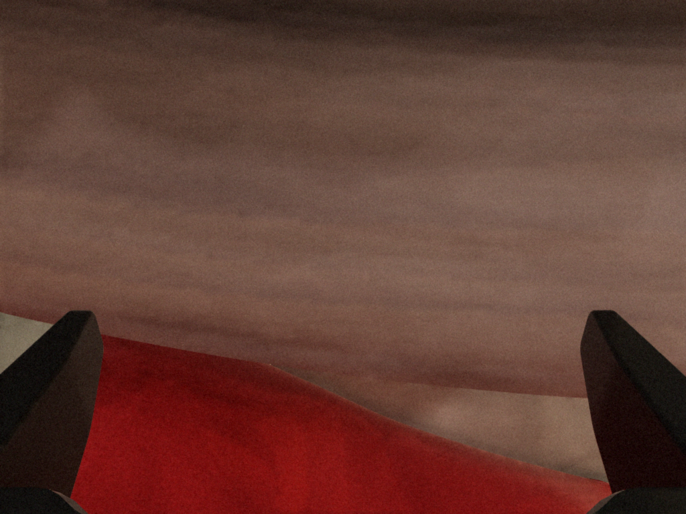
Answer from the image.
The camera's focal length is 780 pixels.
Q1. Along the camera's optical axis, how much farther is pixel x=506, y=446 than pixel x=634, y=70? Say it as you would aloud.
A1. Three hundred eighty-nine millimetres

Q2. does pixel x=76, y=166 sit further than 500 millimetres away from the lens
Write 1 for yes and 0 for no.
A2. 0

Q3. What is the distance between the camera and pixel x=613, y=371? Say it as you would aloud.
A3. One hundred twenty-four millimetres

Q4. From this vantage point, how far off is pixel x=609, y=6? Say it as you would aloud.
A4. Two hundred nine millimetres

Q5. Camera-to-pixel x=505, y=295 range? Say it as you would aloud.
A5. Two hundred twenty-four millimetres

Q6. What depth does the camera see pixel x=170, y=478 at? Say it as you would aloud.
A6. Three hundred ninety-one millimetres

